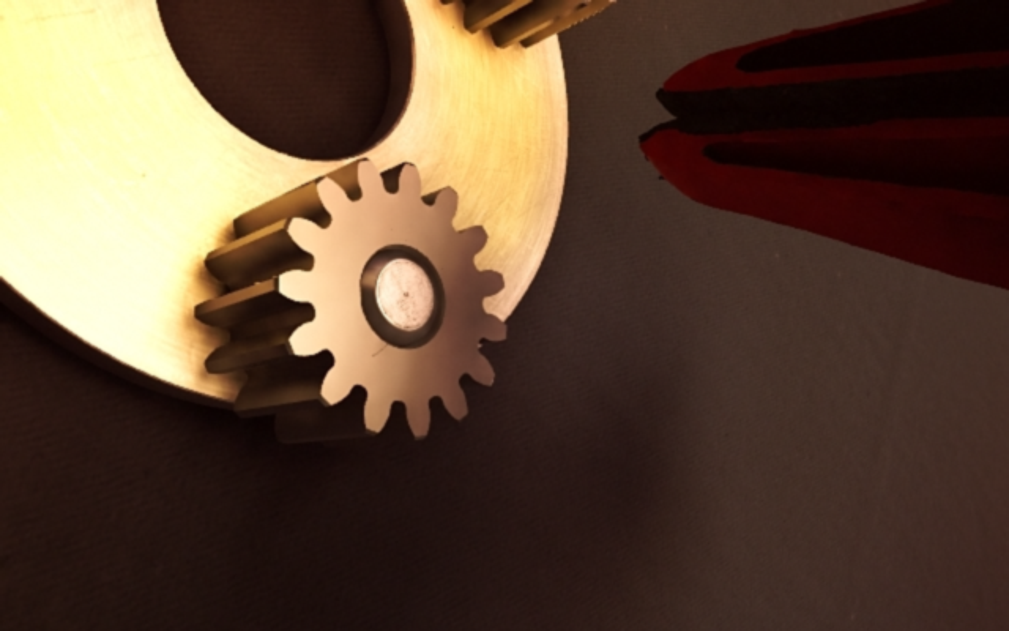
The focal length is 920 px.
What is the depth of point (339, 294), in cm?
12.9
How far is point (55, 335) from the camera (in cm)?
13.2
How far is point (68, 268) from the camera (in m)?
0.13
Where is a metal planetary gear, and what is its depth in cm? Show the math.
Position in the image: (271, 317)
Opposite edges: (219, 373), (474, 261)
Span in pixels = sqrt((474 - 219)**2 + (373 - 261)**2) = 279 px
True span ~ 4.2 cm
Depth = focal length * true span / span in pixels = 920 * 4.2 / 279 = 13.8 cm
